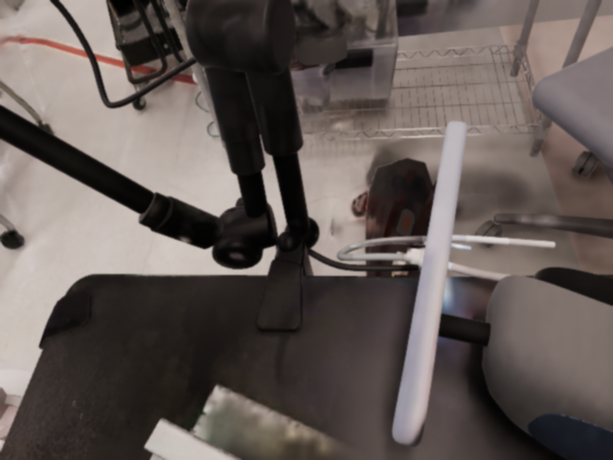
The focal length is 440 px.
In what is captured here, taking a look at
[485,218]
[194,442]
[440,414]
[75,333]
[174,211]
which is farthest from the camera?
[485,218]

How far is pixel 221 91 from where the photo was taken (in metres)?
0.250

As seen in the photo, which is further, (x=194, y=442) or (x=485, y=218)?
(x=485, y=218)

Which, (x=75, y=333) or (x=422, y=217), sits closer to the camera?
(x=75, y=333)

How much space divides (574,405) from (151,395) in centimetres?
23.1

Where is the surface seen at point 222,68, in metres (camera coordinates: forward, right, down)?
(0.242, -0.046, -0.089)

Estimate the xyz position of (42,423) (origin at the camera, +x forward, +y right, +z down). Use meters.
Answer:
(0.278, -0.167, 0.122)

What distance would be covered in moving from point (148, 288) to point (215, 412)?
10.6 centimetres

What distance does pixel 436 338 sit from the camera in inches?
8.18

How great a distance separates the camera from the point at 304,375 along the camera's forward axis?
0.271 metres

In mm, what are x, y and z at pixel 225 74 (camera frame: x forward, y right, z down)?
(244, -45, -86)

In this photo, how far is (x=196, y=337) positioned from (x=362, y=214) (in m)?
0.980

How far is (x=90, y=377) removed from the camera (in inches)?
11.44

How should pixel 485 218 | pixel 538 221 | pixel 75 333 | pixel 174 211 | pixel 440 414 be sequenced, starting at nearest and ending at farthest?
pixel 440 414 → pixel 174 211 → pixel 75 333 → pixel 538 221 → pixel 485 218

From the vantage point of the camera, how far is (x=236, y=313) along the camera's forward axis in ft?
0.986

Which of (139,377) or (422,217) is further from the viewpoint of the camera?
(422,217)

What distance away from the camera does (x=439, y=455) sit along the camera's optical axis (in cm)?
23.7

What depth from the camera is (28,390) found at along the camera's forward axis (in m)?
0.292

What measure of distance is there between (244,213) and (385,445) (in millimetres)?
169

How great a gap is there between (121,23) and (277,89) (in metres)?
1.773

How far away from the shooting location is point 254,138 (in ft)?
0.884

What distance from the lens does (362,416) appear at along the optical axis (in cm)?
25.3

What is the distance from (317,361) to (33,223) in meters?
1.436
